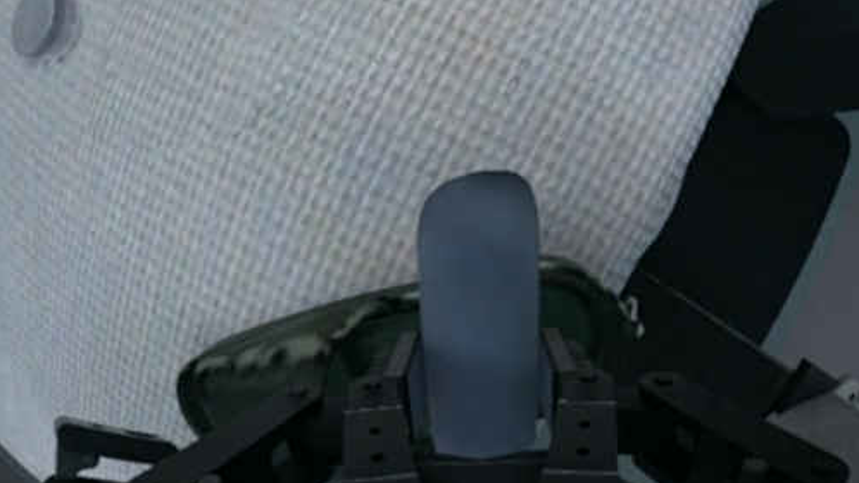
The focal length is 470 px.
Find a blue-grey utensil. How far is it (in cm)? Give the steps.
Pixel: (490, 306)
Opposite edges: (420, 313), (539, 313)
Span in pixels = 539 − 420 = 119 px
True span ≈ 3.8 cm
Depth = focal length × true span ÷ span in pixels = 470 × 3.8 ÷ 119 = 15.0 cm
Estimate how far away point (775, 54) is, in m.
0.54
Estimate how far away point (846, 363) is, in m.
1.10
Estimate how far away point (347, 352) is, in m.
0.25
